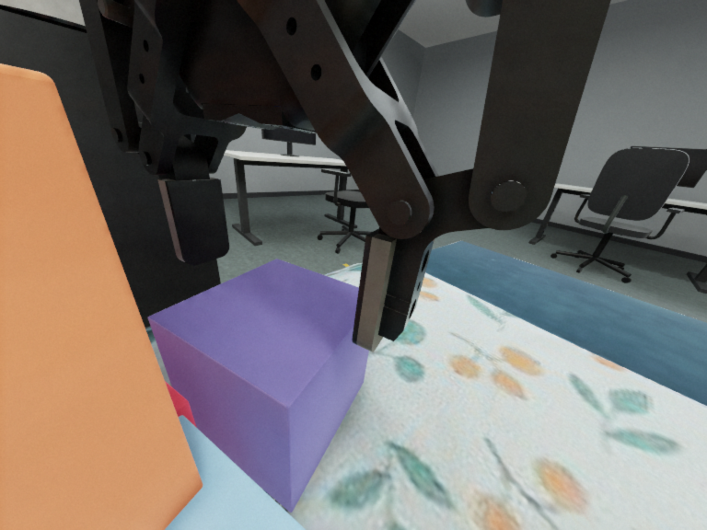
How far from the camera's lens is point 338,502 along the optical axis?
3.97 inches

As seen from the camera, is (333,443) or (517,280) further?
(517,280)

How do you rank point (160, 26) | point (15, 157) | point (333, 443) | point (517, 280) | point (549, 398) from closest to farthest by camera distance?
point (15, 157) → point (160, 26) → point (333, 443) → point (549, 398) → point (517, 280)

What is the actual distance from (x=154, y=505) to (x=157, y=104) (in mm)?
97

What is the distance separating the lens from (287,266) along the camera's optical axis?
142 millimetres

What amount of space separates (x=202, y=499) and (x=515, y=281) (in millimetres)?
375

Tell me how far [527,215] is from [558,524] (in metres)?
0.148

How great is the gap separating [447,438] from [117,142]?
20.8cm

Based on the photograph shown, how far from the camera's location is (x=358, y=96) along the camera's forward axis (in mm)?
41

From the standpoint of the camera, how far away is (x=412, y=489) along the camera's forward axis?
0.108 meters

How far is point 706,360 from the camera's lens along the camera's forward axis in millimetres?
212

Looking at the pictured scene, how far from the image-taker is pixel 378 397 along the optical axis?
146 mm

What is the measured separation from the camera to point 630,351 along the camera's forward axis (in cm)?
21.2

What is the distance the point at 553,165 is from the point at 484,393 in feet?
0.549

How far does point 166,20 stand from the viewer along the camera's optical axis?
56mm

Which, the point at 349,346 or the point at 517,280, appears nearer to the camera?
the point at 349,346

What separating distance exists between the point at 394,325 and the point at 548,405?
16.3cm

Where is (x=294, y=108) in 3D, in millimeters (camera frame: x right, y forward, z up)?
(-14, 56, 38)

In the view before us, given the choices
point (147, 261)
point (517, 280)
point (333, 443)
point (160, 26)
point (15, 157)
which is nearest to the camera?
point (15, 157)

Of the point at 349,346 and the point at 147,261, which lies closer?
the point at 349,346

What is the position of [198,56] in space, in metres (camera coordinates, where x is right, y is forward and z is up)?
(-0.041, 0.063, 0.056)

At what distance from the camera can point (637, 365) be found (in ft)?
0.646

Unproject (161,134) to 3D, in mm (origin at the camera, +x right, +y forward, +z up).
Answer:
(-65, 80, 44)
